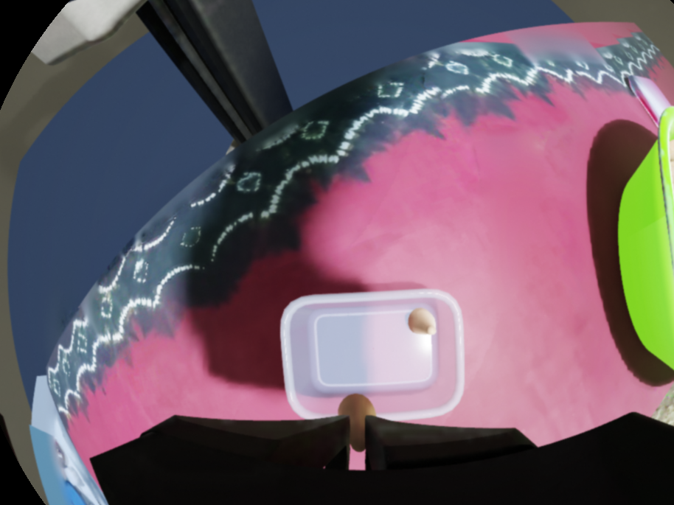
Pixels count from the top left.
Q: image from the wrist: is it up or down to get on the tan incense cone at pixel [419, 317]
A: up
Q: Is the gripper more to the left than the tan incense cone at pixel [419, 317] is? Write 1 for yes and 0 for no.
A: 1
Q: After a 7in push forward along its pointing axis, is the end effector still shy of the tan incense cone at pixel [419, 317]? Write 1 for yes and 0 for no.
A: 0
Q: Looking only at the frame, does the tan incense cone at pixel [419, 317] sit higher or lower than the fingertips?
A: higher
